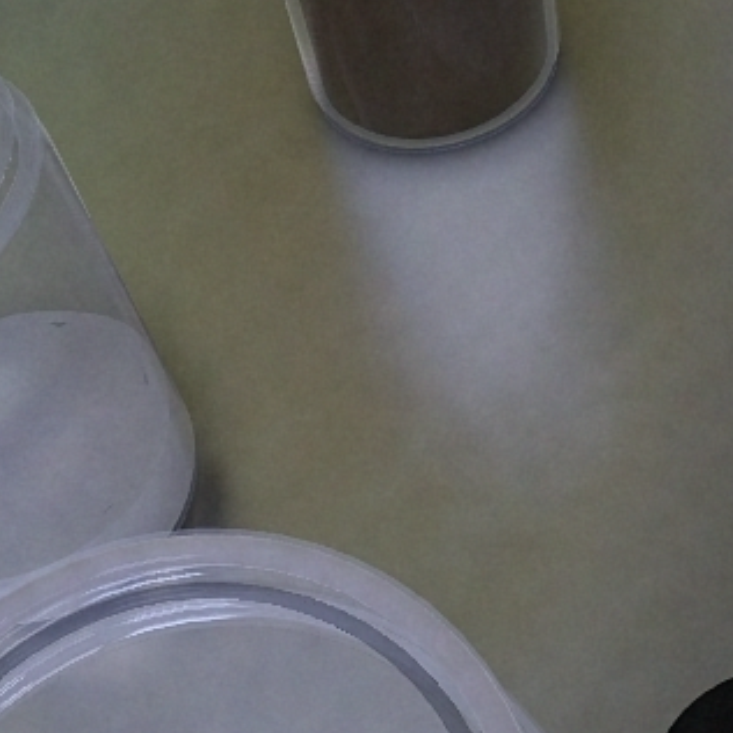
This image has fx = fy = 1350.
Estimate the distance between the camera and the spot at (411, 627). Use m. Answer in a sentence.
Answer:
The camera is 0.081 m from the spot at (411, 627).
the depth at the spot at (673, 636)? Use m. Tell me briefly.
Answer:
Around 0.192 m.
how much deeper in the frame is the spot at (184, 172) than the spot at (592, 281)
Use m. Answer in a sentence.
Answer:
The spot at (184, 172) is farther by 0.037 m.
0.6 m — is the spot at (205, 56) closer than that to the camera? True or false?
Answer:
True.
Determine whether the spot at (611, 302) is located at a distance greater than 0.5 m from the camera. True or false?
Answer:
False.
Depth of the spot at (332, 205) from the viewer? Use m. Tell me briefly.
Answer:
Somewhere near 0.257 m.
